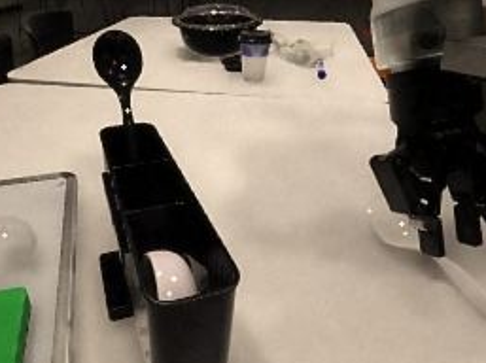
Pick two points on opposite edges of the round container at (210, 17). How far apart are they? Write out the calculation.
Actual size ≈ 25.4 cm
Endpoints: (172, 17), (260, 17)
Apparent size = 260 - 172 = 88 px
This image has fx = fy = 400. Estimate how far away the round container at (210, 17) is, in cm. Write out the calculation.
Distance from the camera = focal length * actual size / apparent size = 400 * 25.4 / 88 = 115.5 cm
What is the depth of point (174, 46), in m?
1.254
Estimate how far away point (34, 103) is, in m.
0.837
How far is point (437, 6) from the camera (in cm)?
32.4
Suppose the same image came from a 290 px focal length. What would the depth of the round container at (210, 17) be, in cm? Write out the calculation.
Distance from the camera = focal length * actual size / apparent size = 290 * 25.4 / 88 = 83.7 cm
